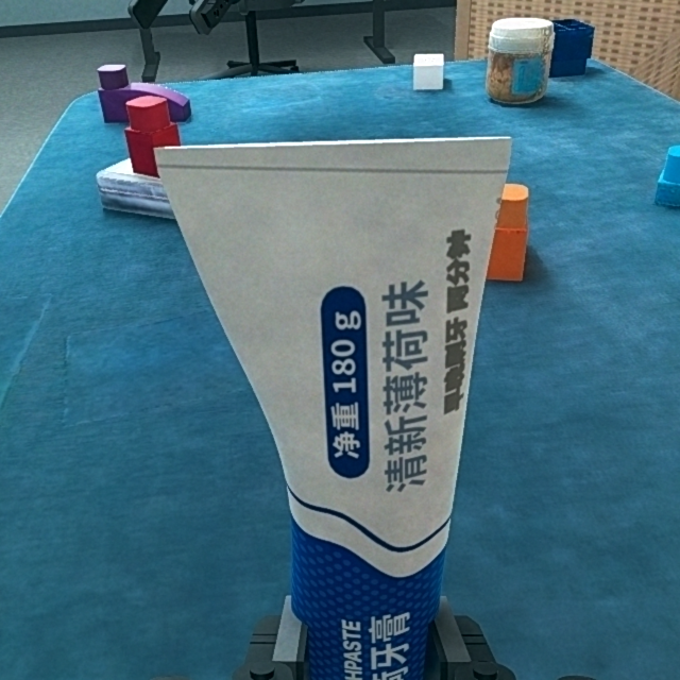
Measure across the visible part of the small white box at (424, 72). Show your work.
Physical size ~ 3.6 cm
Endpoints: (413, 72), (443, 72)
Size in the image = 443 - 413 = 30 px
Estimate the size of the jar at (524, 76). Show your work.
Physical size ~ 6.9 cm
Endpoints: (486, 76), (547, 76)
Size in the image = 547 - 486 = 61 px
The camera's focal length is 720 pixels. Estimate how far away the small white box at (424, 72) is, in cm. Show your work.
Distance from the camera = focal length * physical size / size in the image = 720 * 3.6 / 30 = 86.4 cm
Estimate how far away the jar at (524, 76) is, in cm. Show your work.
Distance from the camera = focal length * physical size / size in the image = 720 * 6.9 / 61 = 81.4 cm
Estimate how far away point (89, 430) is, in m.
0.38
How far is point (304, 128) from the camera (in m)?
0.79
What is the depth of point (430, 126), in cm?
77.3
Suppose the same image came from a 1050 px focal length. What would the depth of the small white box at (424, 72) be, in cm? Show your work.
Distance from the camera = focal length * physical size / size in the image = 1050 * 3.6 / 30 = 126.0 cm
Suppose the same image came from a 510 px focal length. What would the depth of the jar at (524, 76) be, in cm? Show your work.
Distance from the camera = focal length * physical size / size in the image = 510 * 6.9 / 61 = 57.7 cm
